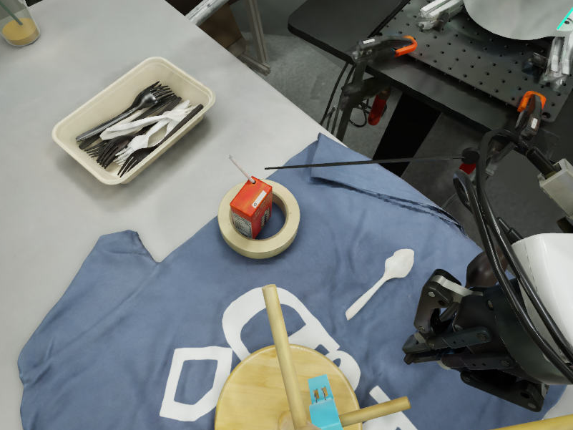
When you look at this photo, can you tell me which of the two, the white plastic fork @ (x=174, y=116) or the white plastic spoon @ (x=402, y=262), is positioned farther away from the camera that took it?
white plastic fork

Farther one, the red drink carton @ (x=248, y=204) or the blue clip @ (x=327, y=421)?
red drink carton

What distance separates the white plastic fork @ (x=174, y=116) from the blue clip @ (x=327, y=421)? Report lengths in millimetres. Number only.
483

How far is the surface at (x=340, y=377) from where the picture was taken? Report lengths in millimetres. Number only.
425

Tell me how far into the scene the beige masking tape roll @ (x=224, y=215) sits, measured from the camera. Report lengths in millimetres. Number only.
495

